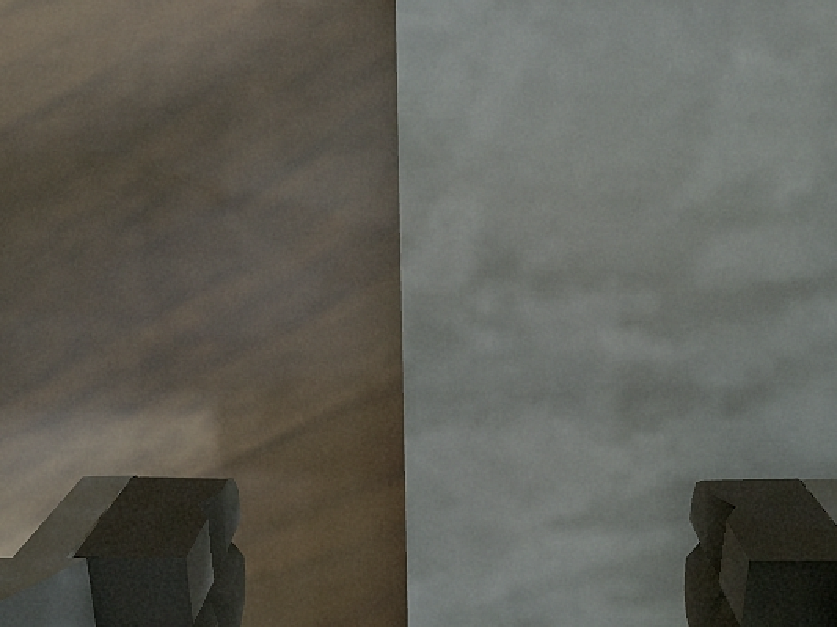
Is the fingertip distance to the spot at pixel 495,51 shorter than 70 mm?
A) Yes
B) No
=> A
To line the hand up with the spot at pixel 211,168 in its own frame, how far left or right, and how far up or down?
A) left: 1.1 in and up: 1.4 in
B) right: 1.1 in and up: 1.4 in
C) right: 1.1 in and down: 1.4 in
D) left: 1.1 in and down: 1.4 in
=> A
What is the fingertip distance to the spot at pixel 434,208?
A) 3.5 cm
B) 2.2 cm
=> A
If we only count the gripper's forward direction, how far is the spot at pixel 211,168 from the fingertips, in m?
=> 0.015 m.
